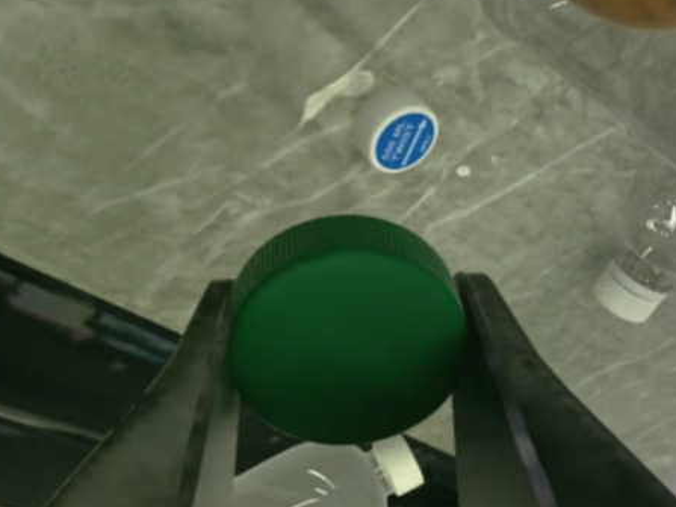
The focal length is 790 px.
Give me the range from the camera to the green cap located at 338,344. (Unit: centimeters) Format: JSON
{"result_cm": 12.6}

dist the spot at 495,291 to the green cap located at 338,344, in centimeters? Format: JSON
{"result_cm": 2.9}

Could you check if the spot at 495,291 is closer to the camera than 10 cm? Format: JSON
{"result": false}

